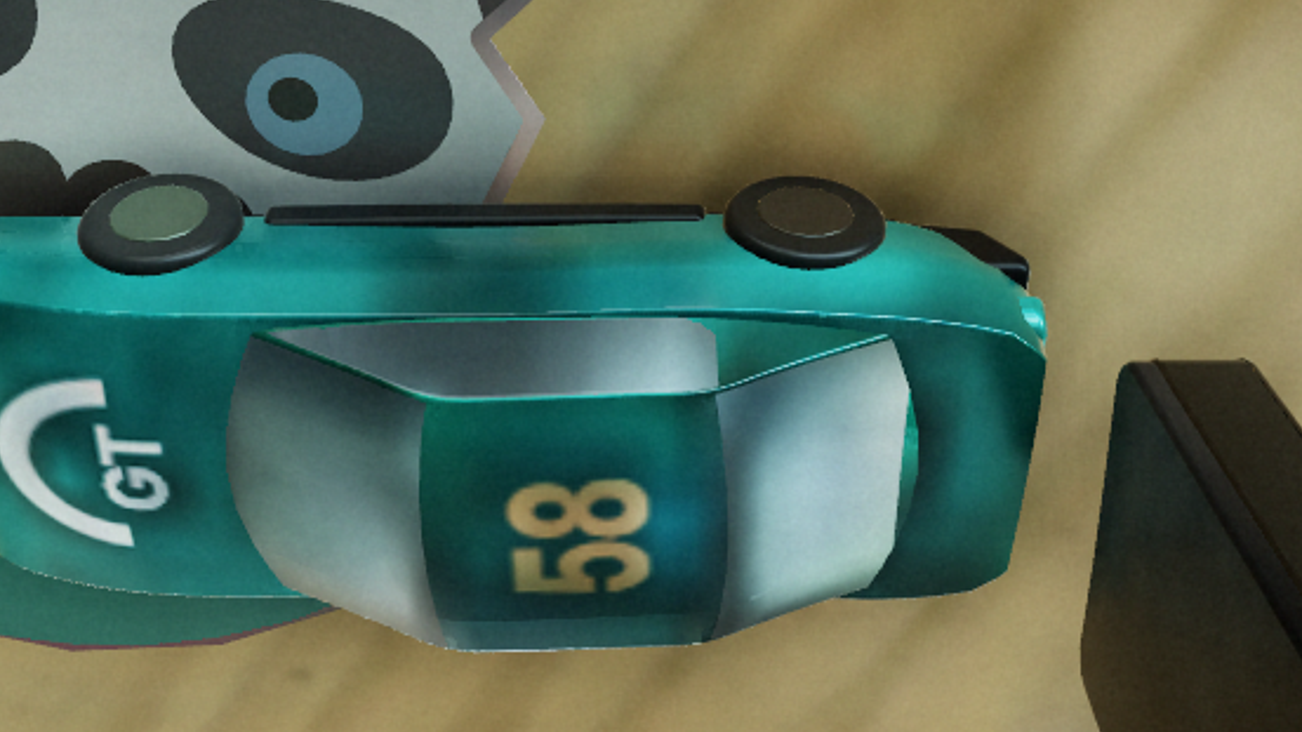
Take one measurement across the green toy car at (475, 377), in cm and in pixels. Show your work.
Actual size ≈ 2.7 cm
Opposite edges: (475, 202), (475, 651)
Size in pixels = 651 - 202 = 449 px
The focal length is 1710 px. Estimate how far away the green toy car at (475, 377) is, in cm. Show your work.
Depth = focal length * actual size / size in pixels = 1710 * 2.7 / 449 = 10.3 cm
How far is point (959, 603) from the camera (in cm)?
13.0
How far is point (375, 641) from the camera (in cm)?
13.3
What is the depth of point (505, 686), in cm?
13.6
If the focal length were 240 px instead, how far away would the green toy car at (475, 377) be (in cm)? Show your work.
Depth = focal length * actual size / size in pixels = 240 * 2.7 / 449 = 1.4 cm
